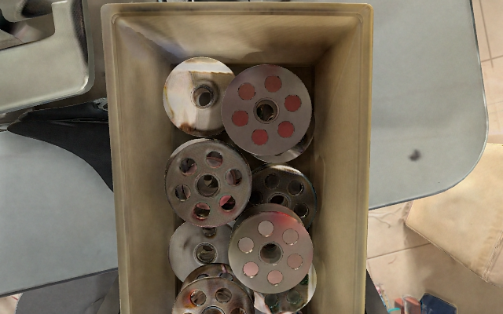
The side-to-side move that centers the gripper on the grey metal bobbin at (190, 177) is 1.6 cm left.
The fingertips will meet the red thread bobbin at (266, 142) after a gripper-frame move of 0.7 cm right, 4.4 cm up and 1.3 cm forward.
Measured from the fingertips in the gripper frame, the white bobbin at (187, 118) lies 1.9 cm left, 4.6 cm up and 2.6 cm forward.
The camera sees the grey metal bobbin at (190, 177) at a depth of 8.7 cm.
